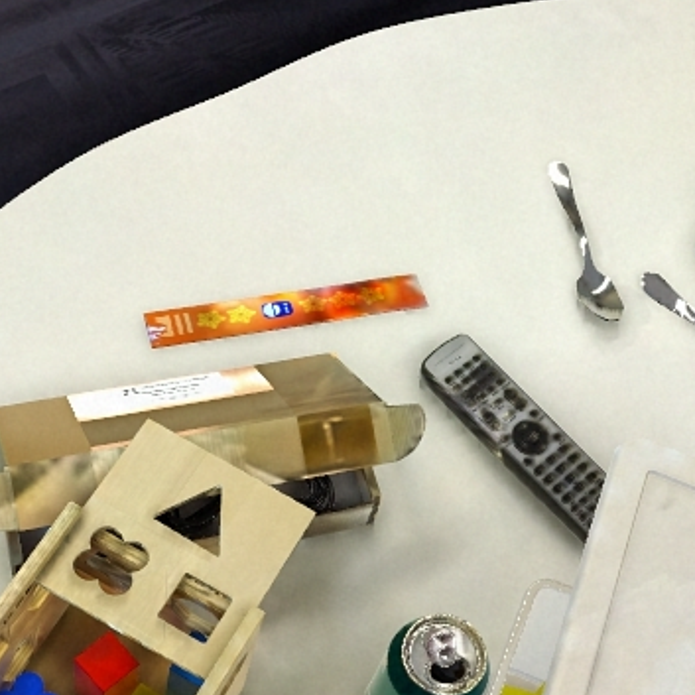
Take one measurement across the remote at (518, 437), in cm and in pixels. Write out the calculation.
Real span ≈ 5.3 cm
Endpoints: (498, 458), (545, 411)
Span in the image = √((545 - 498)² + (458 - 411)²) = 66 px
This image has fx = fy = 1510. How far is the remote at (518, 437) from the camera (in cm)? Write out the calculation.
Depth = focal length × real span / span in the image = 1510 × 5.3 / 66 = 121.3 cm
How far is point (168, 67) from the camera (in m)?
2.233
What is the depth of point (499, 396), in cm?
114.3
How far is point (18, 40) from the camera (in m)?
2.212
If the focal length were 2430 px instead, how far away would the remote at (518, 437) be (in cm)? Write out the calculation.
Depth = focal length × real span / span in the image = 2430 × 5.3 / 66 = 195.1 cm
